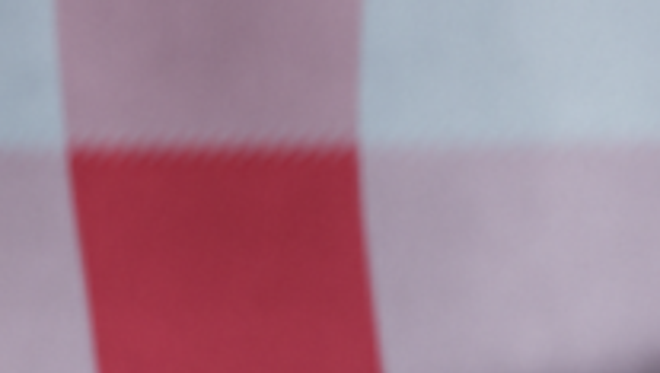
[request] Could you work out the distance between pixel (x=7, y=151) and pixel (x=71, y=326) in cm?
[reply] 2.5 cm
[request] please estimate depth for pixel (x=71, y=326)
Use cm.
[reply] 21.2 cm
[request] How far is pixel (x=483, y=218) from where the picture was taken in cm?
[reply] 21.0 cm
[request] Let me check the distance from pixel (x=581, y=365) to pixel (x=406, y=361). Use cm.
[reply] 2.3 cm
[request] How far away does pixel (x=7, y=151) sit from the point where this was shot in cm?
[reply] 20.6 cm
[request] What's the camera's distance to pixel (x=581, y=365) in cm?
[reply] 21.5 cm
